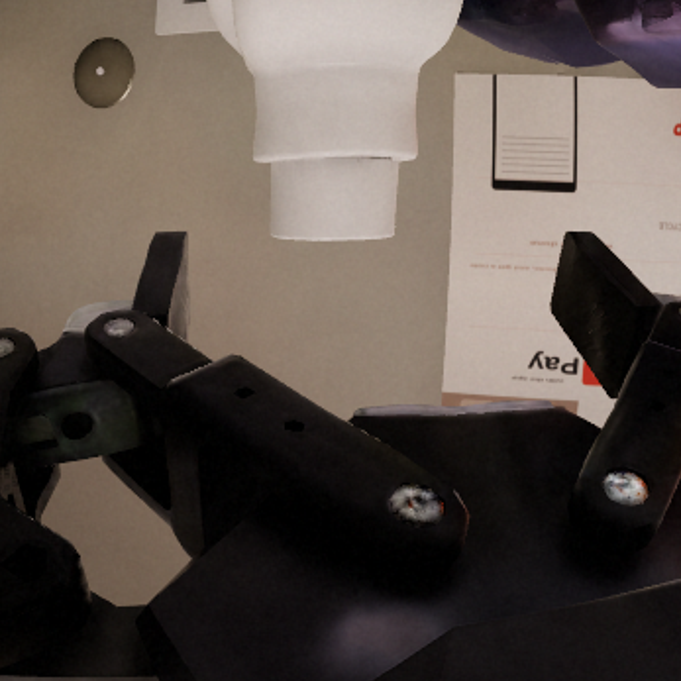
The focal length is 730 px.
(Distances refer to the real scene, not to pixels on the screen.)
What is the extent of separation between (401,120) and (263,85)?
47 millimetres

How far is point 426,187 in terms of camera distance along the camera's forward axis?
34.89 inches

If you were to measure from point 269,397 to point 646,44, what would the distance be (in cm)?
36.3

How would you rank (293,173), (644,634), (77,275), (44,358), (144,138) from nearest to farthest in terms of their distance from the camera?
(644,634) < (44,358) < (293,173) < (144,138) < (77,275)

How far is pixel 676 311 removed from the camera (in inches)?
4.88

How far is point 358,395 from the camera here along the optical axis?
0.953m

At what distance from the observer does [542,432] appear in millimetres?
99

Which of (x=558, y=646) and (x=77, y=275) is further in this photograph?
(x=77, y=275)

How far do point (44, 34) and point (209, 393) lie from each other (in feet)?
3.590

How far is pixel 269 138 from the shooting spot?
0.739 ft

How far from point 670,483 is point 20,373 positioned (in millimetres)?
88

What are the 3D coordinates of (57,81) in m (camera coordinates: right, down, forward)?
(-0.425, -0.384, 0.982)

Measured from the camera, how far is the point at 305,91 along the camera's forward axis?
21.6 cm

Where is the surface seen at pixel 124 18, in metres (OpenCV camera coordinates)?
(-0.310, -0.461, 0.941)

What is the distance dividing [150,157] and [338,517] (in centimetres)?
96.9

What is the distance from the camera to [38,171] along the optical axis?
1015 millimetres

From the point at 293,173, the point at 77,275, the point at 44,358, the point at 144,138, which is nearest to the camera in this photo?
the point at 44,358

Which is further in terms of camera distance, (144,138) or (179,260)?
(144,138)

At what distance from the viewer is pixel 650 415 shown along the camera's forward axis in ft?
0.299

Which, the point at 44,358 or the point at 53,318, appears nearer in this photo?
the point at 44,358

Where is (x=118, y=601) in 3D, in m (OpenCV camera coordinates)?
(-0.355, 0.439, 1.111)

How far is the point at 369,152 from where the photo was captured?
21.8cm
